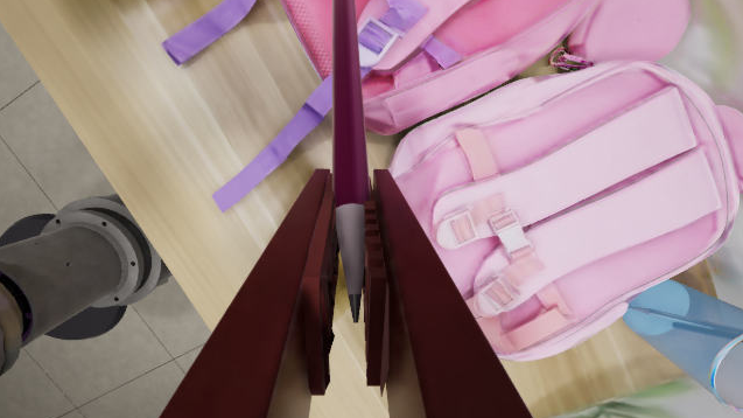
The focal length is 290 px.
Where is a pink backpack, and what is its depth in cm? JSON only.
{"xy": [575, 166], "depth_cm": 27.7}
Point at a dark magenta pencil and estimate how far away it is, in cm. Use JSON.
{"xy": [347, 178], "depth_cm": 5.8}
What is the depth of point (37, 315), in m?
0.274
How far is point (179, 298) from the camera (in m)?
1.224
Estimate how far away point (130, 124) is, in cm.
33.3
